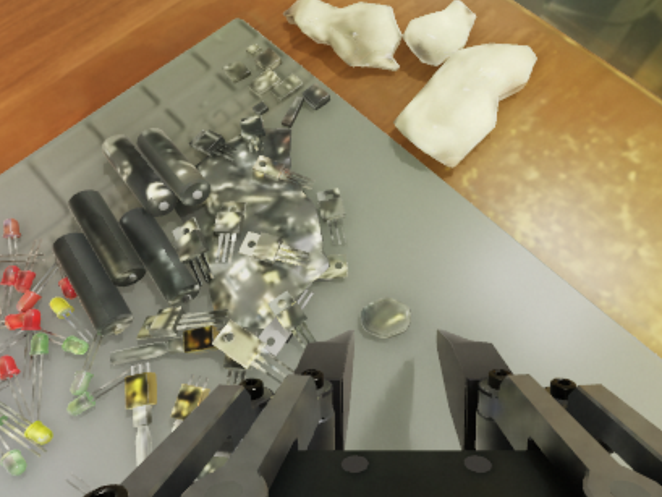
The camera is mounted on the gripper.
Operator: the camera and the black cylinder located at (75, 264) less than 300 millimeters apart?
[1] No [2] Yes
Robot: 2
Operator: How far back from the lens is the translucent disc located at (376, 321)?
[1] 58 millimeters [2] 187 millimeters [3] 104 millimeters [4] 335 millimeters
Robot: 2
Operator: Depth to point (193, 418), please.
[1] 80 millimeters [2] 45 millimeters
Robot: 1
